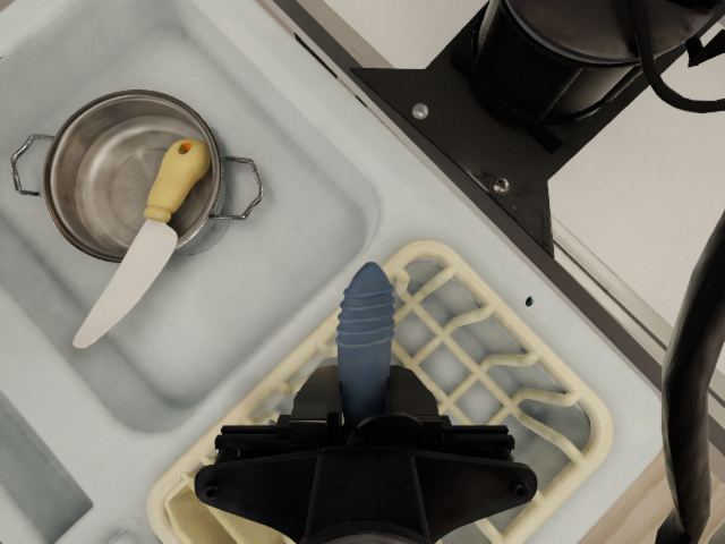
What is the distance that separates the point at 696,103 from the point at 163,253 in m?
0.254

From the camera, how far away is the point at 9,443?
0.244 m

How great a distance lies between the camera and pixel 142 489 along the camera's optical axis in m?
0.218

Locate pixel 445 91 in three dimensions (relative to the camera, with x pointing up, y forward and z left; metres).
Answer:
(0.114, 0.299, -0.053)

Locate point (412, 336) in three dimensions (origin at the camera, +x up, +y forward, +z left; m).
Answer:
(-0.037, 0.277, -0.030)

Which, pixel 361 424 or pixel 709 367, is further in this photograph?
pixel 361 424

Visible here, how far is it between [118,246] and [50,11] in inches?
5.07

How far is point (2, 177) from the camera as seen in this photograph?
293 millimetres

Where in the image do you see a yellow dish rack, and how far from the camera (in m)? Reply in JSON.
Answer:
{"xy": [579, 464], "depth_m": 0.212}

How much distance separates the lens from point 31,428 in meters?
0.259

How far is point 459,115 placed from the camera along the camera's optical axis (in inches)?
11.71

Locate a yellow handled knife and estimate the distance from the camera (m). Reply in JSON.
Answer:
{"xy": [142, 273], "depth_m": 0.249}

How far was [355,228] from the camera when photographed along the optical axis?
0.289 m

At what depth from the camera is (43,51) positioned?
260 millimetres

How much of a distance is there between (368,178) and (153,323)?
0.517 ft

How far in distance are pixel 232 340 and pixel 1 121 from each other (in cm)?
18.3

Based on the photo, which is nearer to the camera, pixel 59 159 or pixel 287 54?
pixel 287 54

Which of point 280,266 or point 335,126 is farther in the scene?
point 280,266

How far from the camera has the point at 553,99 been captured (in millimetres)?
244
